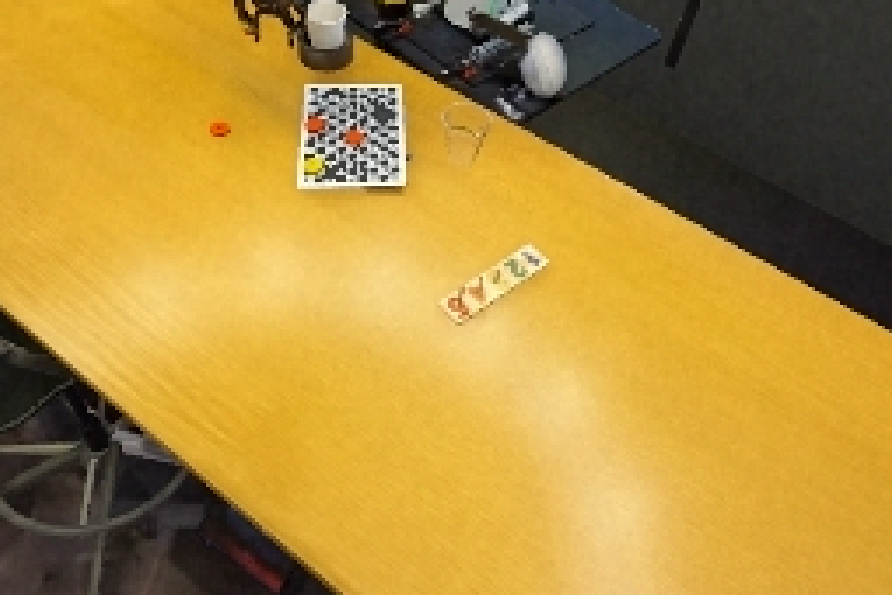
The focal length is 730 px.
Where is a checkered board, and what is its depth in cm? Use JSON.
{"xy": [344, 103], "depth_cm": 150.9}
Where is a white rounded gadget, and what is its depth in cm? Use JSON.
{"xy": [533, 64], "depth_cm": 161.7}
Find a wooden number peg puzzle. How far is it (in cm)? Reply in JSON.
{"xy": [463, 302], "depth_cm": 121.9}
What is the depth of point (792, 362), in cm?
125.0
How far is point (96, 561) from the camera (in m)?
1.685
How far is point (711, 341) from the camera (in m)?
1.255
